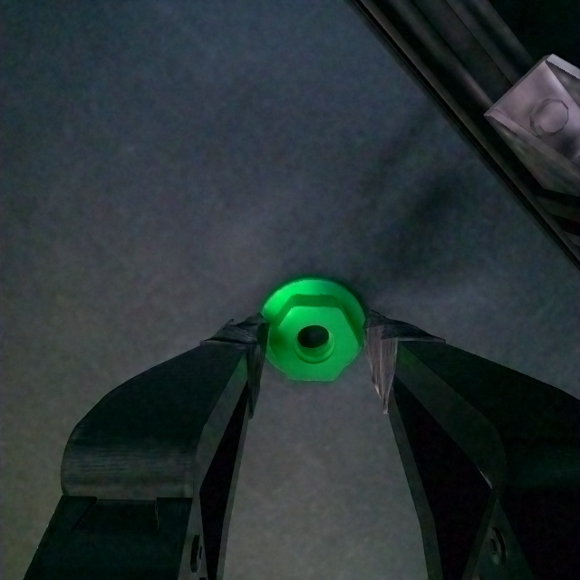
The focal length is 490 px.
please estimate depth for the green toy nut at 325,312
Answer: 14.0 cm.
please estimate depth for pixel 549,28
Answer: 12.5 cm.
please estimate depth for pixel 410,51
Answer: 11.8 cm.
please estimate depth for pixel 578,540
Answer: 6.6 cm.
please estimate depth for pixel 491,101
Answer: 12.1 cm.
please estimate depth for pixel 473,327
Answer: 16.1 cm.
